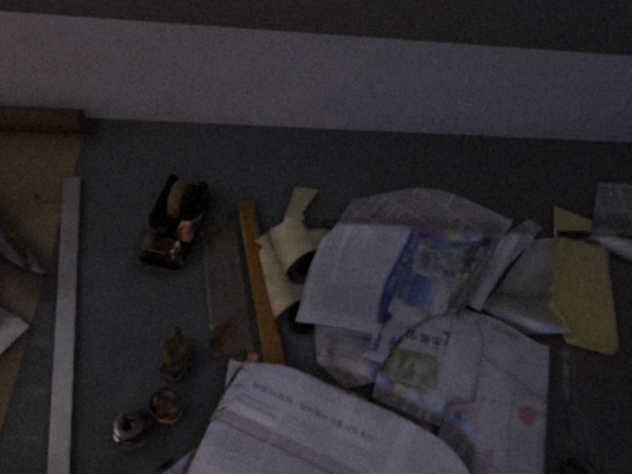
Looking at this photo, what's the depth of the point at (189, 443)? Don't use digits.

Twenty-five inches.

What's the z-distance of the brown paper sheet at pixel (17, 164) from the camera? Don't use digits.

Thirty-four inches.

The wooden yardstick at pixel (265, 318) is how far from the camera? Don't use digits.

Twenty-nine inches.

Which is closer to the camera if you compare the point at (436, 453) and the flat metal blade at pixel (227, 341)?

The point at (436, 453).

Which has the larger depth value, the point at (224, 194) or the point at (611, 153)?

The point at (611, 153).

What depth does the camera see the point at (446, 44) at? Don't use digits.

Thirty-two inches.

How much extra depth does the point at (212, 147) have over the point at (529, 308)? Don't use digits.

Five inches.

